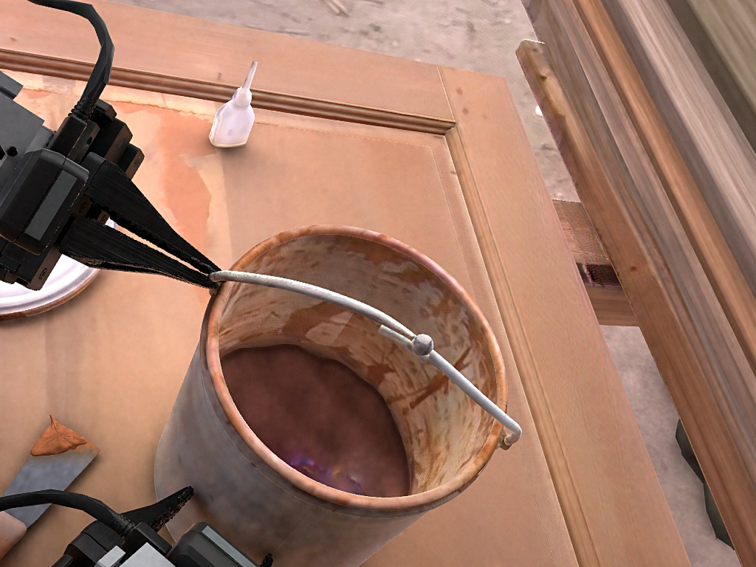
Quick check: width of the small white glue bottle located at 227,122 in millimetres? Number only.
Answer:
35
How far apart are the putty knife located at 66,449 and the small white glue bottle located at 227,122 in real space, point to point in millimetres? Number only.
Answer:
328
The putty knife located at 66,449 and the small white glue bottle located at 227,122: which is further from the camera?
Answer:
small white glue bottle
